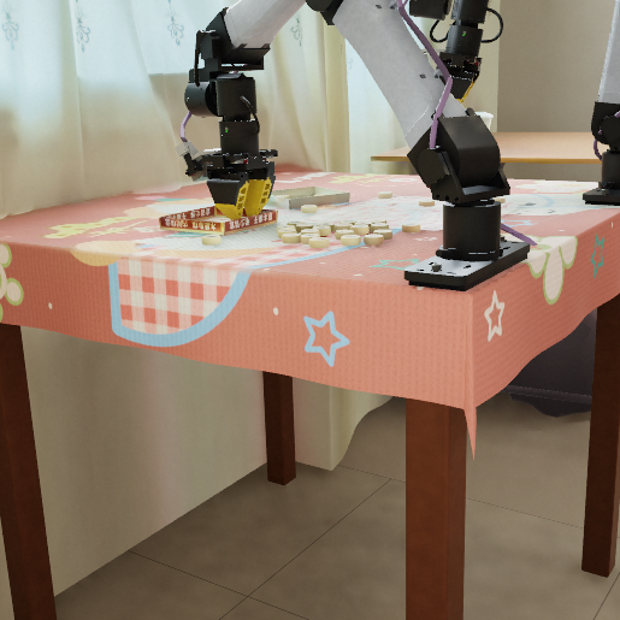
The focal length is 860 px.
Please tell me the depth of the beige tray located at x=341, y=196 as seen from the camera.
Answer:
About 1.47 m.
closest to cam between the spot at x=502, y=238 and the red brown printed box located at x=178, y=222?
Answer:
The spot at x=502, y=238.
Camera distance of the spot at x=302, y=604?
Answer:
About 1.67 m.
What's the z-distance of the spot at x=325, y=509 from the camera?
Answer:
About 2.04 m.
Which is nearer to the camera, would you say: the spot at x=143, y=195 or the spot at x=187, y=95?
Answer:
The spot at x=187, y=95.
